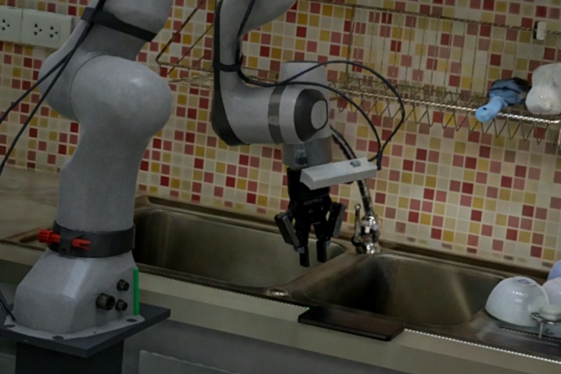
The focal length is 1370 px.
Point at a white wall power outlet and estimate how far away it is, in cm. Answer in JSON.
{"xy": [43, 30], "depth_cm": 289.9}
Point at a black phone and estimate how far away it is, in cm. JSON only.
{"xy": [316, 312], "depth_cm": 213.7}
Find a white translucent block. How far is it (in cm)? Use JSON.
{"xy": [548, 98], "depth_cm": 235.7}
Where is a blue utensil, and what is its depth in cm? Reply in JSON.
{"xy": [516, 92], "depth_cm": 244.8}
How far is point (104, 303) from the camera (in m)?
1.925
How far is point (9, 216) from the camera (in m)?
2.567
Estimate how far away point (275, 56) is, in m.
2.733
